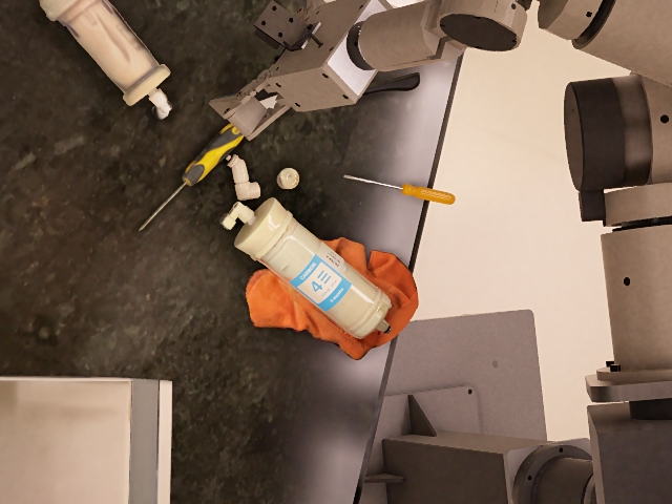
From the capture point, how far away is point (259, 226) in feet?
3.749

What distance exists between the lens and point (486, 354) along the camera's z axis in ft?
6.560

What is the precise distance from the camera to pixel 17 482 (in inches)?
33.11

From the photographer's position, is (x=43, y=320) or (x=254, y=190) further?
(x=254, y=190)

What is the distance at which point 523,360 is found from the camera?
2029 mm

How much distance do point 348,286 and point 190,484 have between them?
0.256 meters

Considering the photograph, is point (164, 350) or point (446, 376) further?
point (446, 376)

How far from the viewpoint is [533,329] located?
6.705 ft

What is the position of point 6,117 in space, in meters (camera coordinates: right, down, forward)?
(-0.319, -0.131, 1.114)

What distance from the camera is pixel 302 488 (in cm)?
120.2

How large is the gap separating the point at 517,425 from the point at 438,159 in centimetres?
83.9

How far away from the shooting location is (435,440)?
70.66 inches

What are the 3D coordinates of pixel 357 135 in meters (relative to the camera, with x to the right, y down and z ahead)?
(0.024, -0.128, 1.266)

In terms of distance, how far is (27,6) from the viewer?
44.56 inches

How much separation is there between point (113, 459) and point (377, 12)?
39.3cm

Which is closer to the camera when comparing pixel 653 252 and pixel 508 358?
pixel 653 252

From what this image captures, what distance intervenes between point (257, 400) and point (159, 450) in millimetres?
310
